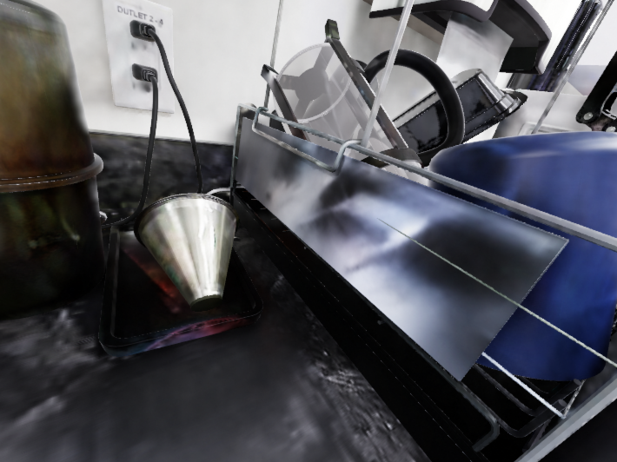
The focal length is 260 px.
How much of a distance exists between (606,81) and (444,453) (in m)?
0.304

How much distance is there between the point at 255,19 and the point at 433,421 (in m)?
0.495

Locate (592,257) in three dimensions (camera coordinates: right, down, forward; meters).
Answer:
(0.124, 0.012, 0.118)

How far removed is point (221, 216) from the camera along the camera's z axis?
250mm

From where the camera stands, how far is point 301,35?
0.424m

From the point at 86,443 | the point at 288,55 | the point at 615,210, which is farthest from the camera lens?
the point at 288,55

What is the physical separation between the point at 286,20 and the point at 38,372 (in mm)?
496

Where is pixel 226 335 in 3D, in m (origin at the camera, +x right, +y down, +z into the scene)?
(-0.071, 0.091, 0.222)

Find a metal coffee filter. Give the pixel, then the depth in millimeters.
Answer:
[195, 240], 225 millimeters

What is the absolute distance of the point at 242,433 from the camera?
0.161 meters

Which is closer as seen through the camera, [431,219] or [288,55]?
[431,219]

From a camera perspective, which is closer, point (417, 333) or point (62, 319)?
point (417, 333)

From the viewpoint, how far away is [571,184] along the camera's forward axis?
0.115 m

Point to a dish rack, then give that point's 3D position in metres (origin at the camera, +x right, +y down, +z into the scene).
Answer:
[388,251], at (0.050, 0.013, 0.168)

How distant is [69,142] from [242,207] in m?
0.213

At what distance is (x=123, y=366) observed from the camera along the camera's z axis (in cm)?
18.0

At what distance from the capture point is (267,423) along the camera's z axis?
16.9 centimetres

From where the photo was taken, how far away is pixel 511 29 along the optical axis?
467 mm

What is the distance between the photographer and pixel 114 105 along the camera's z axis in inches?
13.14
